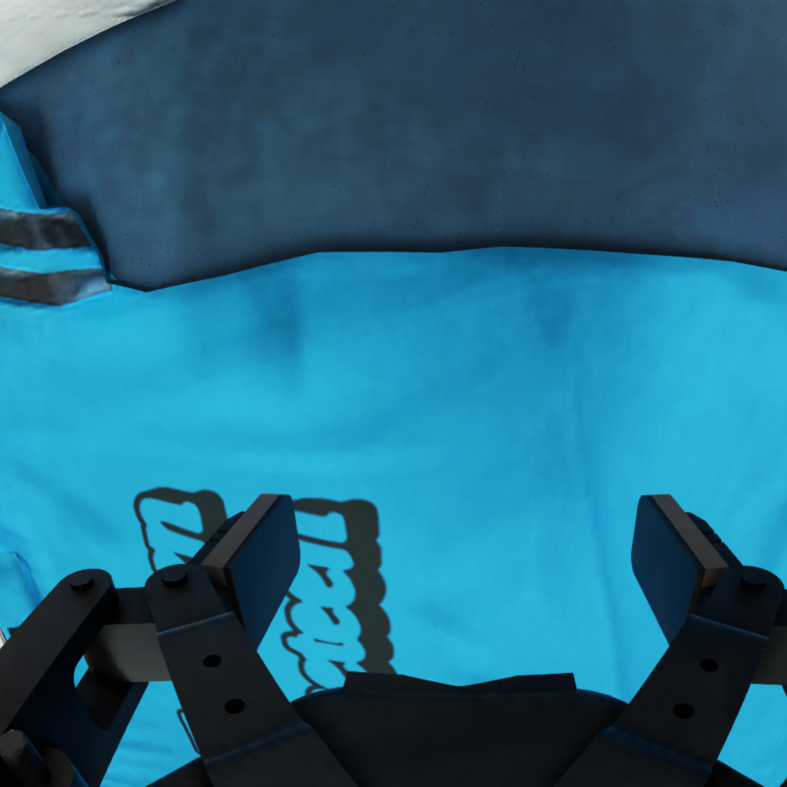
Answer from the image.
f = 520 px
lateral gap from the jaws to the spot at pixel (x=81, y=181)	left 17.5 centimetres
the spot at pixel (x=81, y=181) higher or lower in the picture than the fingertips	higher
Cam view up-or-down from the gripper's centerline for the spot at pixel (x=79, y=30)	up
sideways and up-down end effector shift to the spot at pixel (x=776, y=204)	right 12.7 centimetres, up 9.5 centimetres
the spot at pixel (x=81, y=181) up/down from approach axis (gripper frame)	up 11.4 centimetres
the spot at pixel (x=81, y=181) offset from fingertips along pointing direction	7.4 centimetres
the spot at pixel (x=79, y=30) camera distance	14.3 centimetres
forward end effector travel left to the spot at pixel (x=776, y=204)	7.3 centimetres
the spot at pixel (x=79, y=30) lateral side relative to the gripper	left
